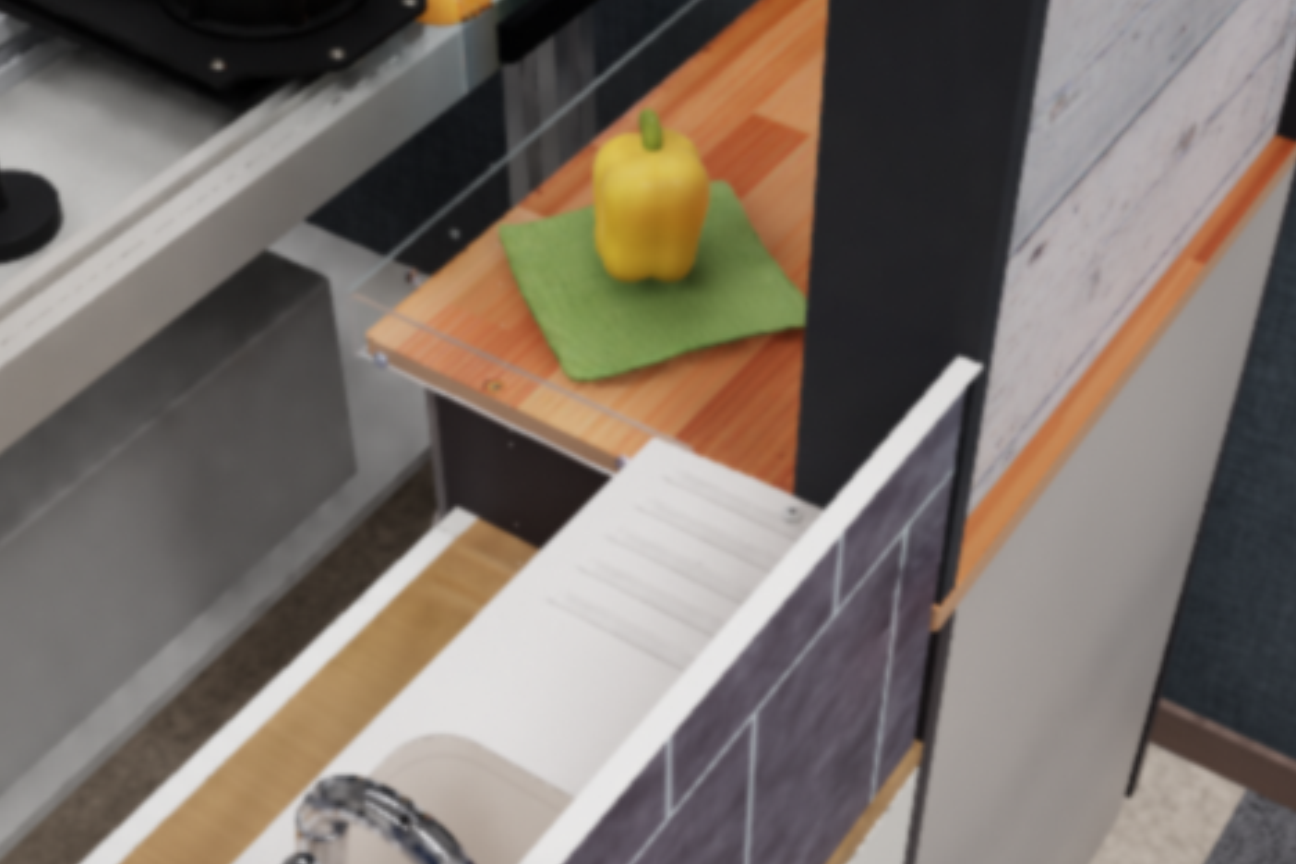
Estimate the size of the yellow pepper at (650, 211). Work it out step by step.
Real size ≈ 6.8 cm
Endpoints: (650, 111), (650, 276)
Size in pixels = 276 - 111 = 165 px
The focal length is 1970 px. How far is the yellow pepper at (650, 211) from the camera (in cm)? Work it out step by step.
Distance = focal length * real size / size in pixels = 1970 * 6.8 / 165 = 81.2 cm
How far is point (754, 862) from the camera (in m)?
0.638
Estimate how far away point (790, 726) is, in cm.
61.2
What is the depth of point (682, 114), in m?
0.917
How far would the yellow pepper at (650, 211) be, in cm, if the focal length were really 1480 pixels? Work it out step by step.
Distance = focal length * real size / size in pixels = 1480 * 6.8 / 165 = 61.0 cm
